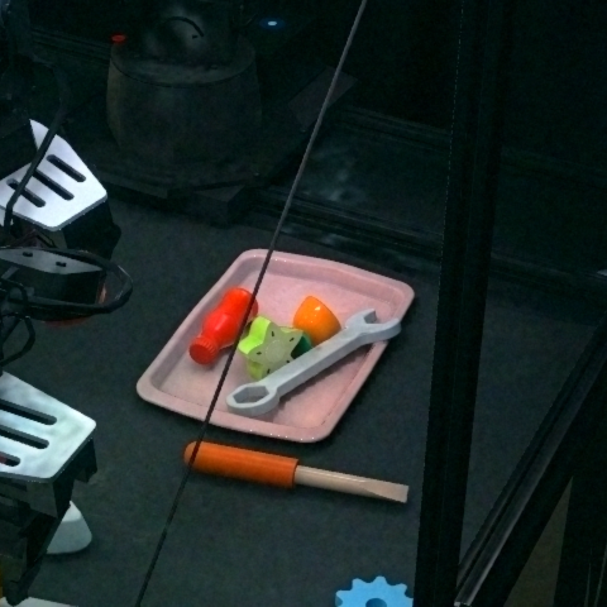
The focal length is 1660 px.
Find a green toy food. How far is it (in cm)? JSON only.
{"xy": [275, 347], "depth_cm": 121.2}
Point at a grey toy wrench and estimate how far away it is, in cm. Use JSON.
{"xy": [316, 359], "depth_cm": 121.8}
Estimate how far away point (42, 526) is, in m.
0.81
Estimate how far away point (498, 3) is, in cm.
74.2
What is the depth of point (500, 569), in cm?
107.6
